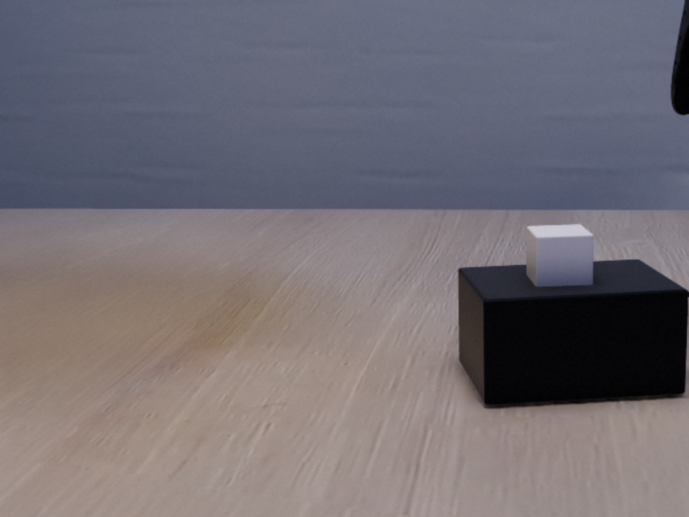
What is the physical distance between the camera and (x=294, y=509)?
0.308 meters

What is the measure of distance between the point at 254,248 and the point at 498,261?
0.480 feet

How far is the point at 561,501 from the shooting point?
12.11 inches

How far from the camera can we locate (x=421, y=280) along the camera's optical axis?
1.852ft

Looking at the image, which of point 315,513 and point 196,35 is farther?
point 196,35

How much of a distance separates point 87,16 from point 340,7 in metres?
0.194

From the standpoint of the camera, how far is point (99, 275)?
600mm

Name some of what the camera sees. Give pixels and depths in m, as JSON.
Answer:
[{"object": "black box", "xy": [522, 336], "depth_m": 0.376}, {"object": "white block", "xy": [557, 259], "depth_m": 0.386}]

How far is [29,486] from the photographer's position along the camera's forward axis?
32.9 centimetres

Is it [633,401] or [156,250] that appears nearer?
[633,401]

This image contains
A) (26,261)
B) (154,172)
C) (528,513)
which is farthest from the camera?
(154,172)

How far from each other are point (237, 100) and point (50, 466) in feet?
1.722

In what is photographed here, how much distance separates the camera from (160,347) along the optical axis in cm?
46.4

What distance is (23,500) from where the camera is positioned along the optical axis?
320mm

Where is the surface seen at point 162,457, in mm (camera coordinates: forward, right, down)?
(348, -57, 62)

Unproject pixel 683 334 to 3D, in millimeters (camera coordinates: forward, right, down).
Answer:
(380, 115, 26)

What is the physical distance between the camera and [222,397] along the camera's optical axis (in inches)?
15.75

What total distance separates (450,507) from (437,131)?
0.532m
